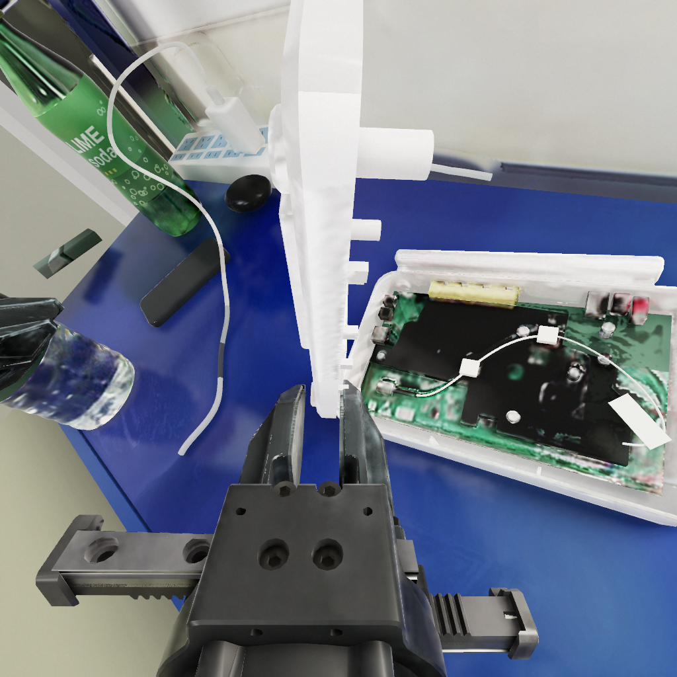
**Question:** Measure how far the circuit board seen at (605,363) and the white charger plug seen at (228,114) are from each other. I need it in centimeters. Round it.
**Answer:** 39

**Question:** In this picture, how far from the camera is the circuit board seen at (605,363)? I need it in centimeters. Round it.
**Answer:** 19

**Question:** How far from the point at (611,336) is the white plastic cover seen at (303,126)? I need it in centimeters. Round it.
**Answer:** 23

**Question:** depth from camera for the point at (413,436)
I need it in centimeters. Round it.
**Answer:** 23

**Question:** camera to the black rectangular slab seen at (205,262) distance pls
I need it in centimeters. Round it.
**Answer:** 40

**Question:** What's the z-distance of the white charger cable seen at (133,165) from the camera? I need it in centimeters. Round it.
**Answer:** 34

